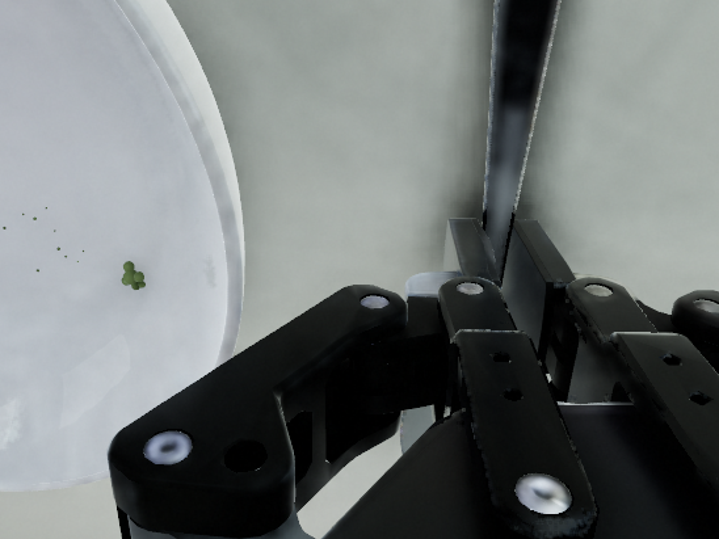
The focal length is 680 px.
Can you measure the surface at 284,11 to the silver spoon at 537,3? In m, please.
About 0.055 m apart.
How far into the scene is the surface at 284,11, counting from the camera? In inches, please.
Maybe 5.9 in.
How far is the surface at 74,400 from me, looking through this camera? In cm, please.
The camera is 19.1 cm from the surface at 74,400.
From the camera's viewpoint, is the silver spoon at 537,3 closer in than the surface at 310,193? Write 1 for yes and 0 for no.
1
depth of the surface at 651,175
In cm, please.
It's roughly 16.1 cm from the lens.
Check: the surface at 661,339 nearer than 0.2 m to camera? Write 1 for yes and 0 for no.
1
